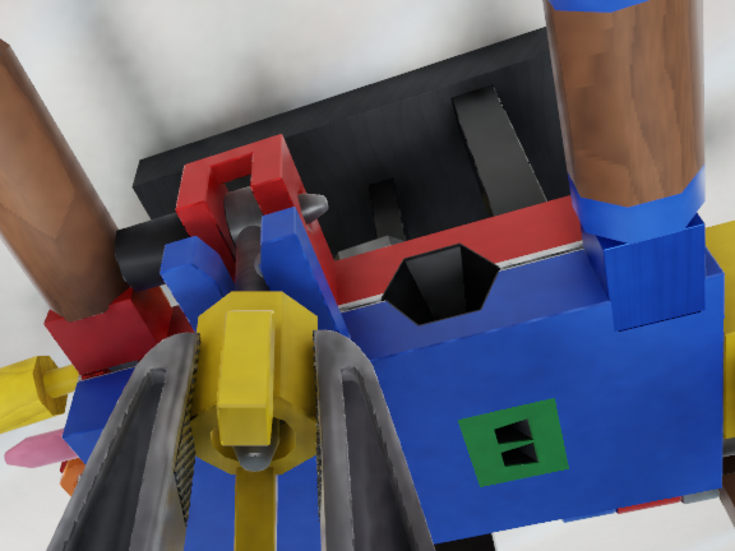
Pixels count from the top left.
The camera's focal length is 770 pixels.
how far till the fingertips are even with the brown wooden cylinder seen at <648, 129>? 0.016 metres
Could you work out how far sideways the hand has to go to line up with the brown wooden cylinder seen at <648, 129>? right 0.056 metres
